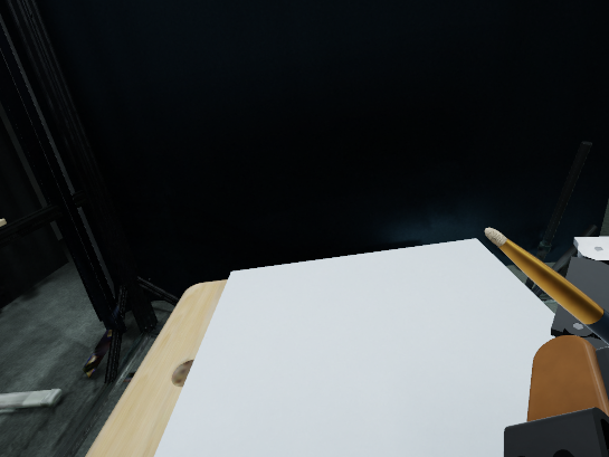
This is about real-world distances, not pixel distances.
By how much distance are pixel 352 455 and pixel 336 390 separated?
0.077 m

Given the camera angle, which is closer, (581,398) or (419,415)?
(581,398)

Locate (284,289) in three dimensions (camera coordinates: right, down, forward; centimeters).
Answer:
(-3.7, 11.4, 63.0)

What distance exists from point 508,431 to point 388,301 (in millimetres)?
487

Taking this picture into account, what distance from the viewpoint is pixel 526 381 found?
0.385m

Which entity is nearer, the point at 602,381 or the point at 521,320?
the point at 602,381

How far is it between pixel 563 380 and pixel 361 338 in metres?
0.418

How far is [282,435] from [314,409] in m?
0.044

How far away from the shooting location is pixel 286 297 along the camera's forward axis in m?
0.606

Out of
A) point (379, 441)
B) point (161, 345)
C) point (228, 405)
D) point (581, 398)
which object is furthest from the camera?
point (161, 345)

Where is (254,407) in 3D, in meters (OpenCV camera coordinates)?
(-0.059, 0.210, 0.409)

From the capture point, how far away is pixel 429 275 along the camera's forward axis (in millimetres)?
601

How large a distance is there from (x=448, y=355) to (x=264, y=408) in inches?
9.16

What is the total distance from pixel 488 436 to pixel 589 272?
0.766 feet

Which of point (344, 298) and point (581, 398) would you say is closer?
point (581, 398)

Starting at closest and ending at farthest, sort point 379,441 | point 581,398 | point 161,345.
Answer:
point 581,398, point 379,441, point 161,345

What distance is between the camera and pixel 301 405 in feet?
1.319

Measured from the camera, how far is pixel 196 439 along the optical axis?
0.382m

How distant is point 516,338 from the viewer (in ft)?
1.456

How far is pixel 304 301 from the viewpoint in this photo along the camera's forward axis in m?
0.588

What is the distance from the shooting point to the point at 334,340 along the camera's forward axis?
19.31 inches

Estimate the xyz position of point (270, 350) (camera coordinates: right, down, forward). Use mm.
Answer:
(-48, 173, 492)

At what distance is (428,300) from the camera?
54.0 centimetres
